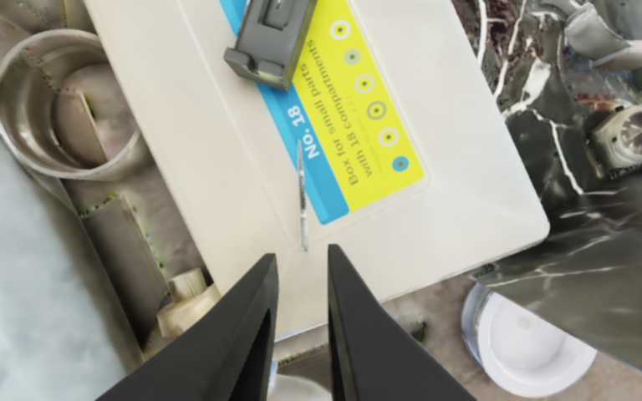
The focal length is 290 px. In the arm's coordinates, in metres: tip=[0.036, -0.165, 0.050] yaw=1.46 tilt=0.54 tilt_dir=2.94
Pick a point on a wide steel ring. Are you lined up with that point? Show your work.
Wide steel ring: at (27, 63)
Spot straight below the gripper: (303, 243)
Gap right in the image ≈ -0.142 m
Gap up in the image ≈ 0.089 m
Image right, in the arm's axes = (cos(yaw), sin(yaw)) = (cos(1.46), sin(1.46)) = (0.111, 0.994)
Image up, in the arm's axes = (-sin(yaw), cos(yaw)) = (-0.994, 0.111)
Move = gap right · image right + gap up · image up = -0.142 · (0.111, 0.994) + 0.089 · (-0.994, 0.111) = (-0.104, -0.131) m
New position = tip + move = (0.036, -0.165) + (-0.104, -0.131) = (-0.068, -0.296) m
Length of the move = √((-0.104)² + (-0.131)²) = 0.167 m
Lined up (within 0.02 m)? 0.167 ≥ 0.02, so no
